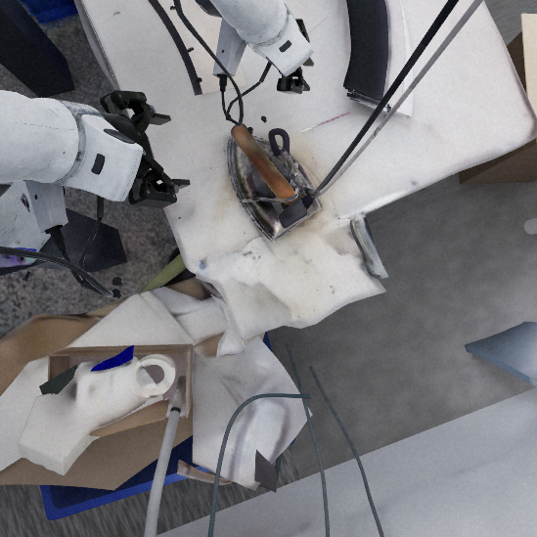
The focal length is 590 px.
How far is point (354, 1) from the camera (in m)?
1.225
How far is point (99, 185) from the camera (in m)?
0.611
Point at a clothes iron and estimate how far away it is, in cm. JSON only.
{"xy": [273, 186], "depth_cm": 109.6}
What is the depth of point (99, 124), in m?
0.613
